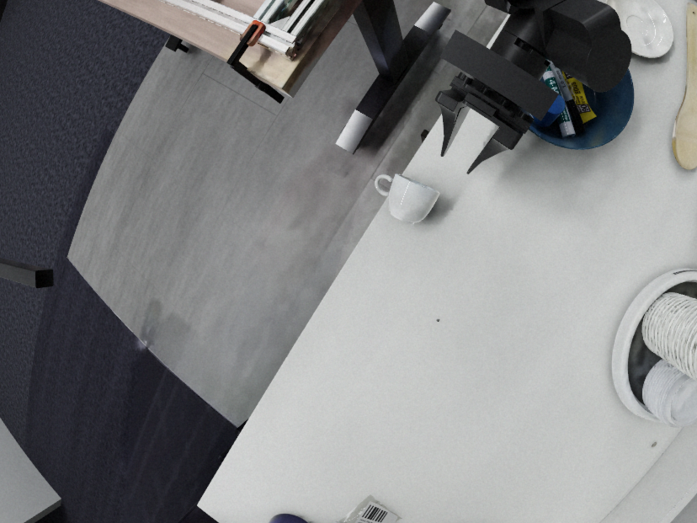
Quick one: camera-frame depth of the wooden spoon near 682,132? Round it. 15 inches
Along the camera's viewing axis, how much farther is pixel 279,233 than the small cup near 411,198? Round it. 40 inches
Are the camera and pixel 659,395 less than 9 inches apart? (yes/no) no
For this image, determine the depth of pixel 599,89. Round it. 10 inches
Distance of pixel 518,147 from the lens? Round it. 18 inches
